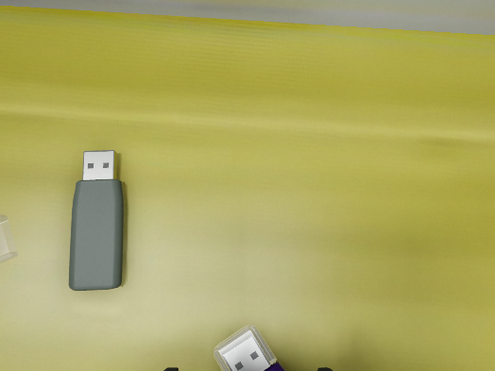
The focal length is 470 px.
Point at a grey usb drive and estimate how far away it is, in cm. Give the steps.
Location: (93, 256)
Endpoints: (95, 289), (99, 150)
Apparent span = √((99 - 95)² + (289 - 150)²) = 139 px
True span ≈ 5.0 cm
Distance = focal length × true span / apparent span = 470 × 5.0 / 139 = 16.9 cm
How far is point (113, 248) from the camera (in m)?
0.17
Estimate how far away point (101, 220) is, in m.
0.17
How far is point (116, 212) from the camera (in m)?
0.17
